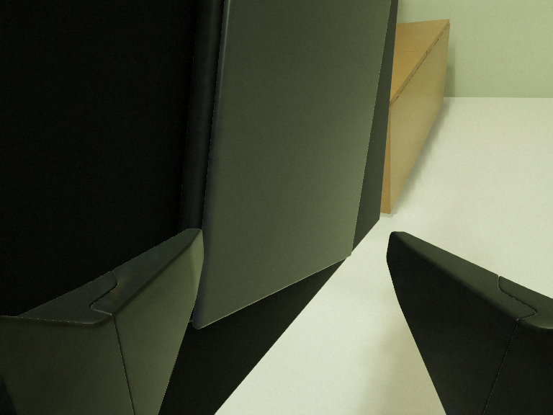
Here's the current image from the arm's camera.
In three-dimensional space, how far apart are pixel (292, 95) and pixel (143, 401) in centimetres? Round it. 18
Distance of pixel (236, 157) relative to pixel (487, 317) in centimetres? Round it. 13
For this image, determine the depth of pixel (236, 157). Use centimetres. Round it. 18
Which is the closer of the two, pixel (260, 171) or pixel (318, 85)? pixel (260, 171)
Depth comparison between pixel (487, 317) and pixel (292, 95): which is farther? pixel (292, 95)
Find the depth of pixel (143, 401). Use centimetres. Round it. 7
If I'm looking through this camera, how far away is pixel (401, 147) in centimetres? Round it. 135
